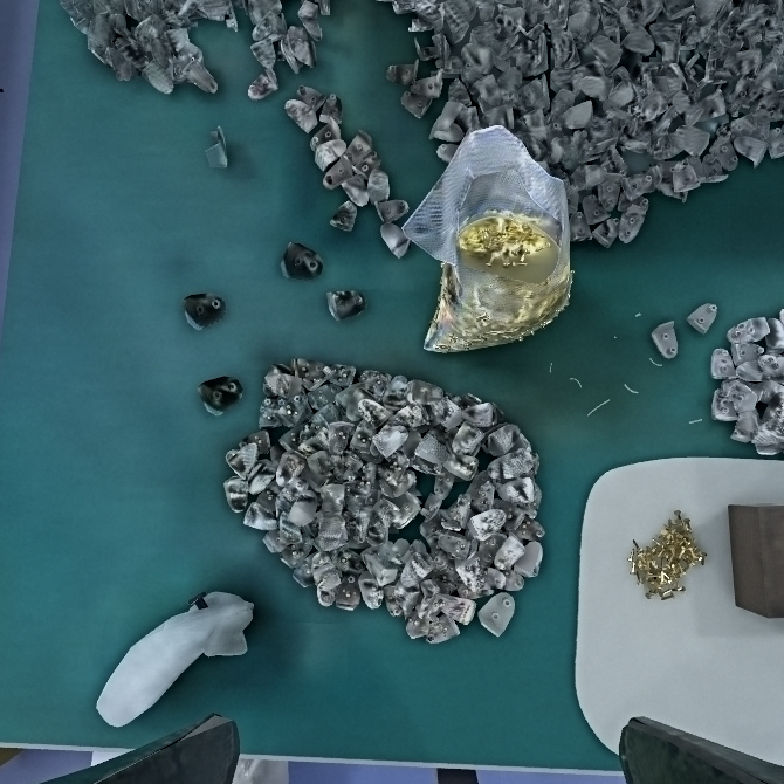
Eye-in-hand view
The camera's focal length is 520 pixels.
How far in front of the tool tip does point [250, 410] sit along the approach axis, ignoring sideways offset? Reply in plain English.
The forward distance from the fingertips along the gripper's axis to point [250, 410] is 314 mm.
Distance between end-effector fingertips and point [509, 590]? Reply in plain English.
From the fingertips, the distance to point [509, 590] comes to 303 mm.
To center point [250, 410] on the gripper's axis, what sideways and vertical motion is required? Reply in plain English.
To line the gripper up with point [250, 410] in its own frame, it should move 135 mm to the left and 46 mm down.
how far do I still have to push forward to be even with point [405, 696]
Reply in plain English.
To be level with point [405, 696], the gripper must still advance 207 mm.
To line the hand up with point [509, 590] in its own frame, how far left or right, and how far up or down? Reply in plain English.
Aligning the claw with point [509, 590] in the gripper frame takes 72 mm to the right and 168 mm down.
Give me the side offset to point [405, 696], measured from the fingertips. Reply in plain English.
Lining my fingers up with point [405, 696] takes a sideways move of 9 mm to the left.
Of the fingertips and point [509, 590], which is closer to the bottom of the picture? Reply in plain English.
The fingertips are closer to the bottom edge than point [509, 590].
